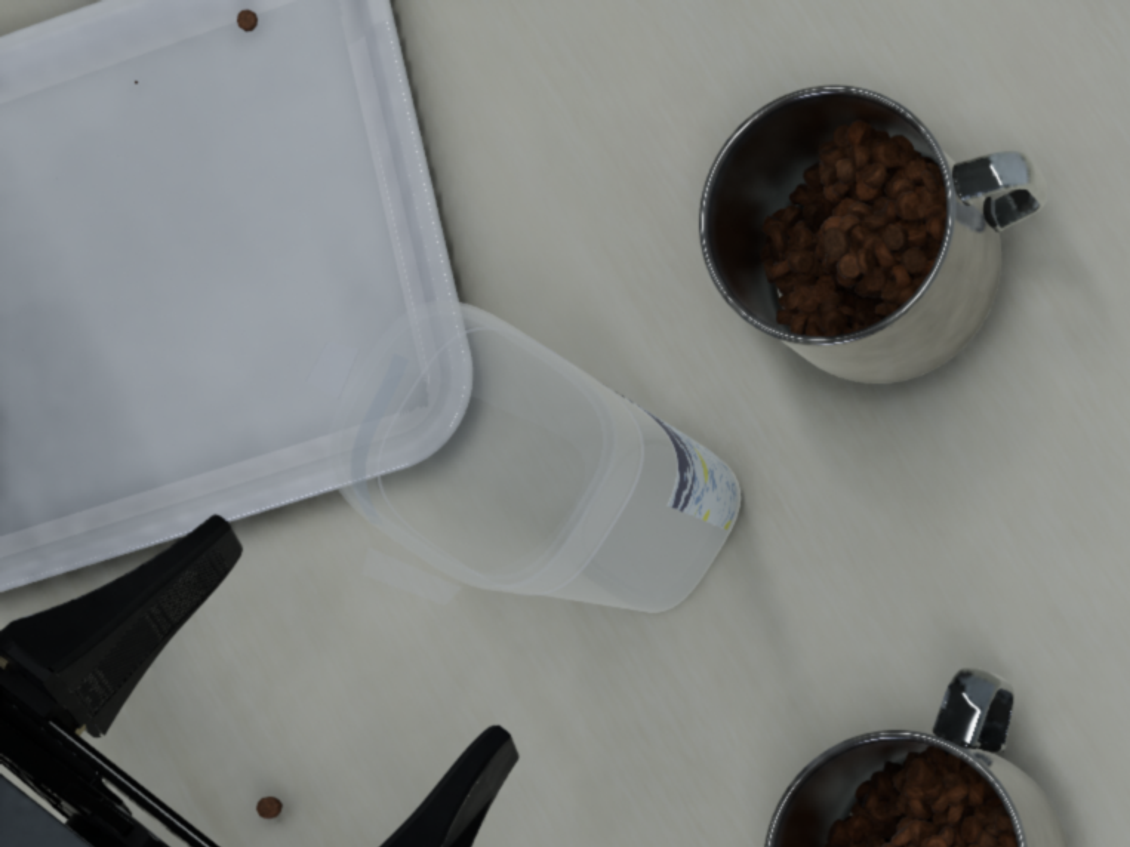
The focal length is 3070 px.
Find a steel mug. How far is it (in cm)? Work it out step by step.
Position in the image: (775, 156)
Opposite edges: (793, 349), (914, 114)
Apparent size = √((914 − 793)² + (349 − 114)²) = 264 px
True size ≈ 8.0 cm
Depth = focal length × true size / apparent size = 3070 × 8.0 / 264 = 93.0 cm
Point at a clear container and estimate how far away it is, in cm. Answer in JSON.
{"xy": [572, 490], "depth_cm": 102.6}
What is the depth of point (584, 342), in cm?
104.2
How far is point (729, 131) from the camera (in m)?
1.04
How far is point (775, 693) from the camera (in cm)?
101.0
